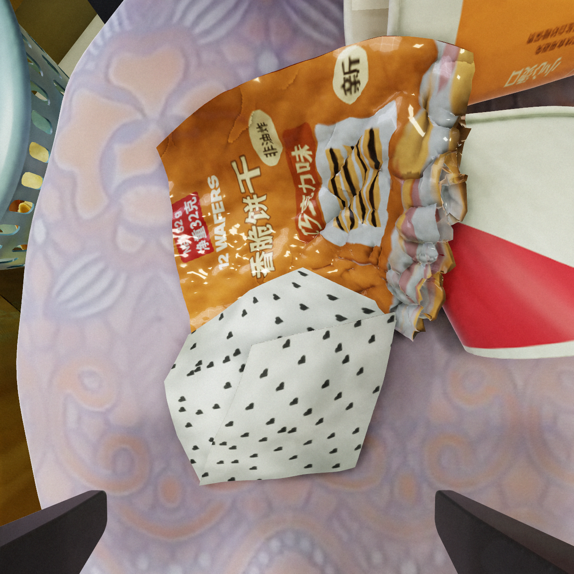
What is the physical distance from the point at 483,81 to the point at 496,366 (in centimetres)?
10.9

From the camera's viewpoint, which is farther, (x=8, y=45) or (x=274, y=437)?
(x=8, y=45)

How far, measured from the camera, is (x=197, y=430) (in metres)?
0.12

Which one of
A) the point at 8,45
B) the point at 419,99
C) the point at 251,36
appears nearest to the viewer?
the point at 419,99

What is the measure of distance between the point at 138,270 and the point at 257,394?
0.236 feet

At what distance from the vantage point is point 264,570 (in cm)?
12.3

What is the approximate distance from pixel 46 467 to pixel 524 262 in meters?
0.20

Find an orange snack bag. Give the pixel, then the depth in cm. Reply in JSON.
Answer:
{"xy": [372, 223], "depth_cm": 9.4}

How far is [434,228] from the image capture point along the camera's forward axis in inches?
2.99

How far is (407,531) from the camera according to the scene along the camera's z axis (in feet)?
0.40

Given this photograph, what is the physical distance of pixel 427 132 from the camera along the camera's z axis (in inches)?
2.85

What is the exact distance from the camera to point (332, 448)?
0.11 m

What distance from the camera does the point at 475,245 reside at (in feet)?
0.28

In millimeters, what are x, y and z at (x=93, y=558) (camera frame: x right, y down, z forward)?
(-86, 120, 123)

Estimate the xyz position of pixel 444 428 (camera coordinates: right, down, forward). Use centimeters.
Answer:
(6.9, 6.2, 12.1)

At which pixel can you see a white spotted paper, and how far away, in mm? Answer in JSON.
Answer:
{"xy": [283, 390], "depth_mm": 96}

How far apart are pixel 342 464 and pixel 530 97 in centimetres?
17.4

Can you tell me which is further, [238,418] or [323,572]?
[323,572]

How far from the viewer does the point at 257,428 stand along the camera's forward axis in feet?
0.33
